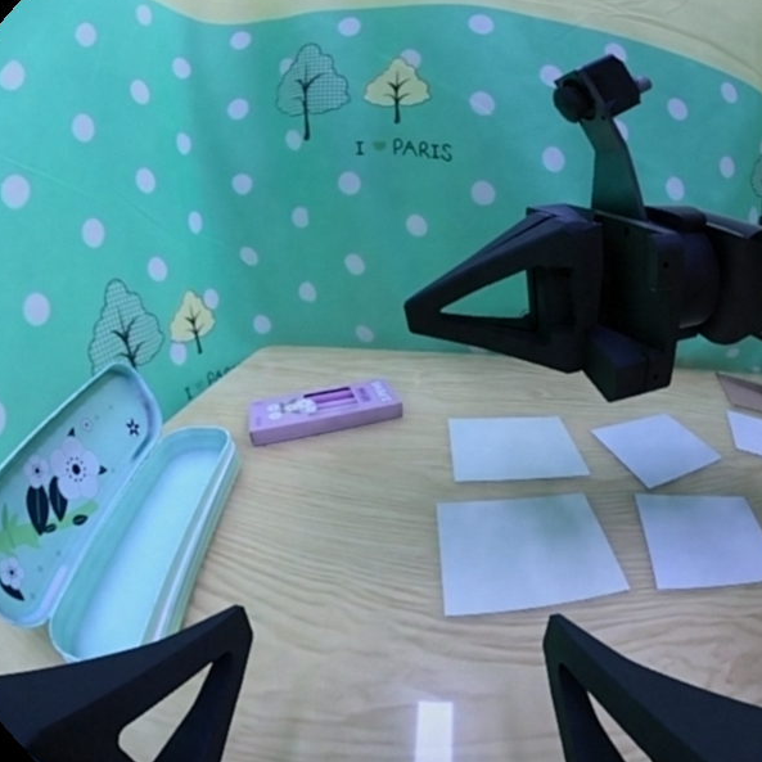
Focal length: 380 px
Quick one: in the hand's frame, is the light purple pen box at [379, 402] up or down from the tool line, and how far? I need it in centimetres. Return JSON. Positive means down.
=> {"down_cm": -0.5}
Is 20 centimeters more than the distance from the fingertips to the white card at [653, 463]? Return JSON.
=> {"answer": false}
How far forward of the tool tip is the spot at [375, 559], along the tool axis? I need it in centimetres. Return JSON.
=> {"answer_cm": 11.2}
